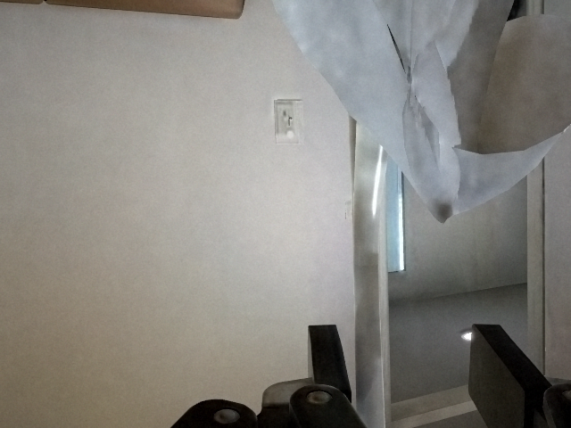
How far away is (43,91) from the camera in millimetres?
1760

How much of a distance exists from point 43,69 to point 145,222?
21.86 inches

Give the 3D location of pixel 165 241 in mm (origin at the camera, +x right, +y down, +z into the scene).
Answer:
(-396, 90, 1946)

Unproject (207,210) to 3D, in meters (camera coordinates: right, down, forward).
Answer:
(-0.265, -0.011, 2.004)

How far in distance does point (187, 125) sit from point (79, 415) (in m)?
0.991

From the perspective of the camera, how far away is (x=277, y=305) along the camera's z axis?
2.138 metres

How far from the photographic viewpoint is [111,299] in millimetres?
1880

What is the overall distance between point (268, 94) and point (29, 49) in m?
0.774

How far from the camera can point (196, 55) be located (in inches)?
77.09

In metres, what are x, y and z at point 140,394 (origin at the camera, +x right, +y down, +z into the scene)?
(-0.477, 0.594, 1.938)

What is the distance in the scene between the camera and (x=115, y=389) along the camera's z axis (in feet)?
6.239

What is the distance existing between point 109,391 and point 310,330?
1.907 metres

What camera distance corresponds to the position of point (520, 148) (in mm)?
137

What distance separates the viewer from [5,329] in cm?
175.1

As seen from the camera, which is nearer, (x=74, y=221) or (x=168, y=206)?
(x=74, y=221)

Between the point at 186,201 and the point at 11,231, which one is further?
the point at 186,201

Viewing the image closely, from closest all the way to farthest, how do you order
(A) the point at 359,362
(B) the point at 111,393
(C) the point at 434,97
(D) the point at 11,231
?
1. (C) the point at 434,97
2. (A) the point at 359,362
3. (D) the point at 11,231
4. (B) the point at 111,393

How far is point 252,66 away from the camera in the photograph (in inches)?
80.59

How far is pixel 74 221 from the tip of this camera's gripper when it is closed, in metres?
1.790

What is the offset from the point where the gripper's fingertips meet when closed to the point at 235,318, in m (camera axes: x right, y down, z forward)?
(-0.206, 0.328, 1.906)

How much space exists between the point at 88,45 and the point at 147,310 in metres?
0.859

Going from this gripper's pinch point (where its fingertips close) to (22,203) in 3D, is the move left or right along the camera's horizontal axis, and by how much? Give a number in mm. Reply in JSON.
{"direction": "left", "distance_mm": 813}

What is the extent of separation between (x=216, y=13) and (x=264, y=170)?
1.800 feet

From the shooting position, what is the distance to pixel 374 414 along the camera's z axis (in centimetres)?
14.8

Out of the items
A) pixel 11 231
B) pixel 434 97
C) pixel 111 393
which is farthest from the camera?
pixel 111 393

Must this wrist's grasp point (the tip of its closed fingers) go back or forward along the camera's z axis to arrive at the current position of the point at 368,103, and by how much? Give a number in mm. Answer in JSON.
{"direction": "back", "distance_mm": 76}
